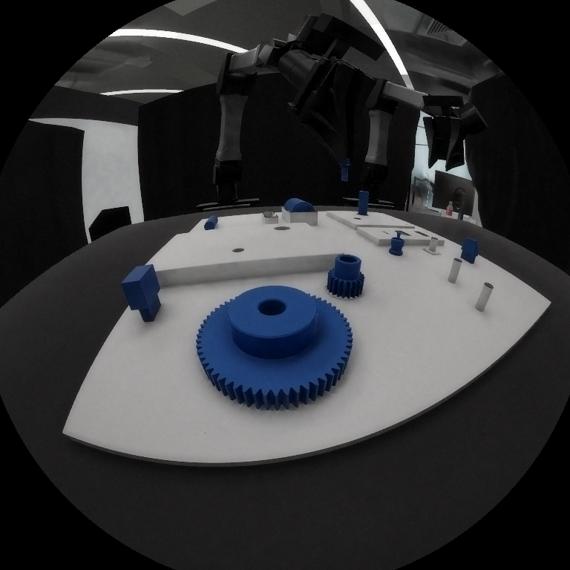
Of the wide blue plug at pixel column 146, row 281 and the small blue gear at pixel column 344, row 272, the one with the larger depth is the small blue gear.
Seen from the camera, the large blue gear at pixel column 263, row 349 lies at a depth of 2.6 inches.
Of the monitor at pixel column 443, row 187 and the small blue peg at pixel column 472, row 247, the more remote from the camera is the monitor.
